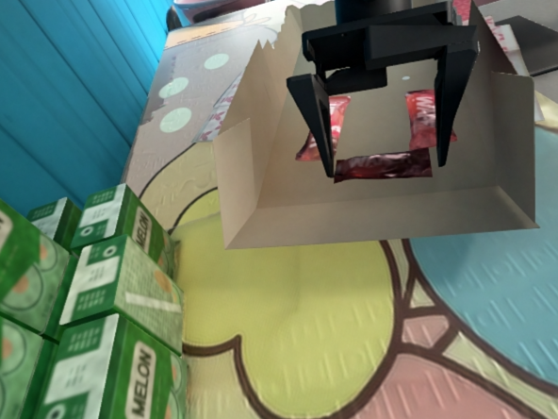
Along the camera's viewing axis, the wafer packet seen at (417, 165) is 25.3 cm out.
The real-world distance between the wafer packet seen at (417, 165) and the drink carton seen at (140, 400) is approximately 23.3 cm.
In this photo, of the drink carton seen at (140, 400) and the spot at pixel (217, 102), the one closer to the camera is the drink carton seen at (140, 400).
Along the camera's viewing axis, the spot at pixel (102, 361) is 14.7 cm out.
The depth at the spot at pixel (161, 410) is 16.9 cm.
The camera is separated from the spot at pixel (350, 207) by 25.1 cm.
The depth at the spot at pixel (471, 88) is 28.6 cm.
Looking at the spot at pixel (330, 37) and the spot at pixel (17, 340), the camera sits closer to the spot at pixel (17, 340).
